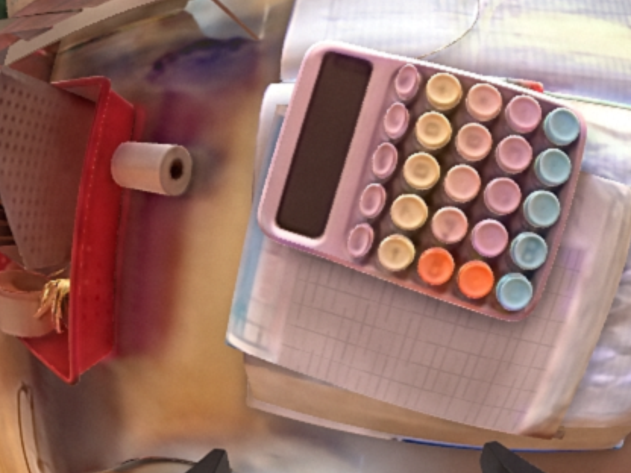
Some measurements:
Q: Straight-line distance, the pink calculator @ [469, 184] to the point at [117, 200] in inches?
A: 11.2 inches
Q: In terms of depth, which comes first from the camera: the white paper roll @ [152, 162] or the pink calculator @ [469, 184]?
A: The pink calculator
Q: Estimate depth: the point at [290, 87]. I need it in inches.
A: 8.5 inches
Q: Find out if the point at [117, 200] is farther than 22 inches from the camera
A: No
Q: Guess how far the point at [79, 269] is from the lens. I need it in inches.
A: 10.2 inches
